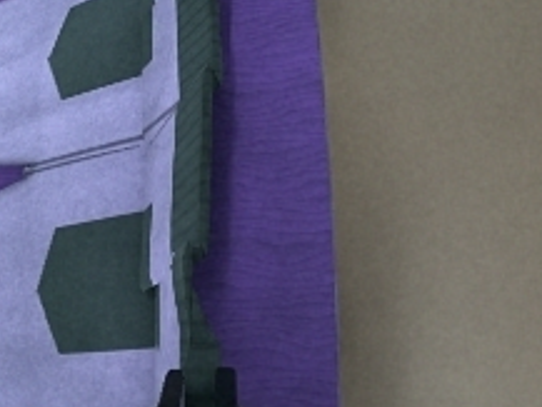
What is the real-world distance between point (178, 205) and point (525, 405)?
233mm

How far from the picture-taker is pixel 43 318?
0.255 metres

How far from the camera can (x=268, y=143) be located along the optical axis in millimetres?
261

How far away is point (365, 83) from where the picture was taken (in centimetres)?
34.7

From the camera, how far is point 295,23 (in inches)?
10.87

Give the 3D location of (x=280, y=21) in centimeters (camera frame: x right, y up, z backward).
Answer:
(0.6, 10.0, -27.8)

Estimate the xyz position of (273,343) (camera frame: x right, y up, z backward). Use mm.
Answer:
(1, -63, -235)

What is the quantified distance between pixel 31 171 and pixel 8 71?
77mm

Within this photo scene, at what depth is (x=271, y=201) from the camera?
0.830ft

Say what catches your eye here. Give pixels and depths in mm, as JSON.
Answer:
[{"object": "cloth", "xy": [76, 243], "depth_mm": 260}]

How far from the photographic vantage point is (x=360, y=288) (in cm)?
31.4

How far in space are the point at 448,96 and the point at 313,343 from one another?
0.195 metres

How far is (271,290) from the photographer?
0.242m

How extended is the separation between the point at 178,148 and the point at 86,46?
0.122 meters

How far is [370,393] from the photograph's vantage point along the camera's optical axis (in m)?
0.296
